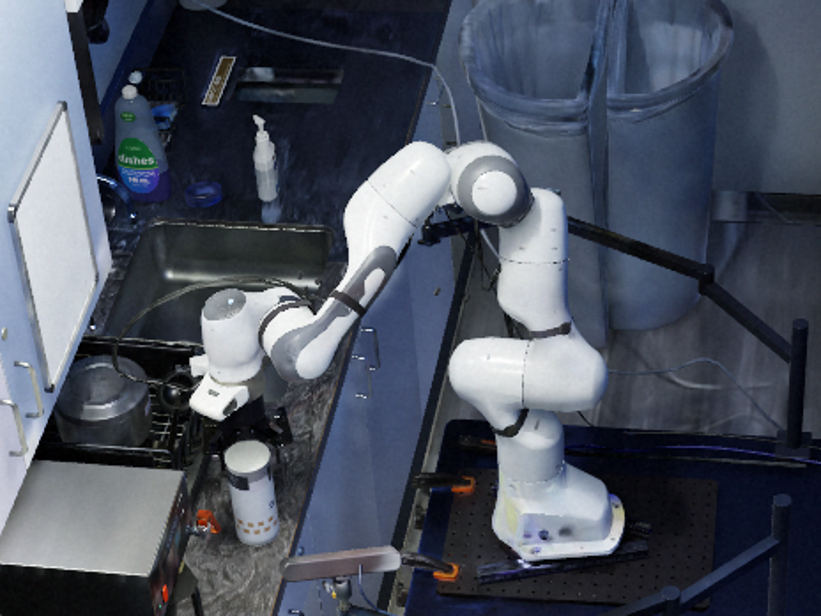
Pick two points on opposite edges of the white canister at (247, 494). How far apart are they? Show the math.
Real span ≈ 7.1 cm
Edges: (231, 496), (273, 491)
Span in pixels = √((273 - 231)² + (496 - 491)²) = 42 px
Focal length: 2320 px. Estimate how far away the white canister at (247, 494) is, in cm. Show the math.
Depth = focal length · real span / span in pixels = 2320 · 7.1 / 42 = 392.2 cm
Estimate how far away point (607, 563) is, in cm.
393.5
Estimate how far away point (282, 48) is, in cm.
507.3
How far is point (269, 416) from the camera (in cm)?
379.8
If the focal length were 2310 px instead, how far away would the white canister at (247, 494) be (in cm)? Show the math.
Depth = focal length · real span / span in pixels = 2310 · 7.1 / 42 = 390.5 cm
